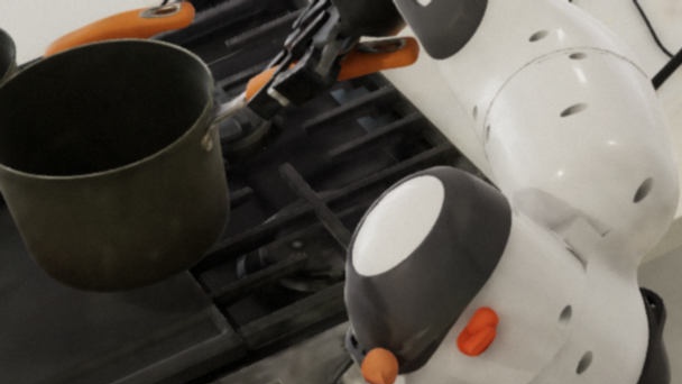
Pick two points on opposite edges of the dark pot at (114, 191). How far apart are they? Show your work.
Physical span: about 21.6 cm
Opposite edges: (94, 291), (146, 39)
Span in the image = sqrt((146 - 94)^2 + (291 - 39)^2) = 257 px
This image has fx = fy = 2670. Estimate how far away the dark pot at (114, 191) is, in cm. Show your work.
Depth = focal length * physical span / span in the image = 2670 * 21.6 / 257 = 224.4 cm
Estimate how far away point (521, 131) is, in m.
1.553
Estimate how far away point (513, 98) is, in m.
1.576
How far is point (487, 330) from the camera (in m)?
1.453
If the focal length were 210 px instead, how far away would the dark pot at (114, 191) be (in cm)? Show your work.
Depth = focal length * physical span / span in the image = 210 * 21.6 / 257 = 17.6 cm
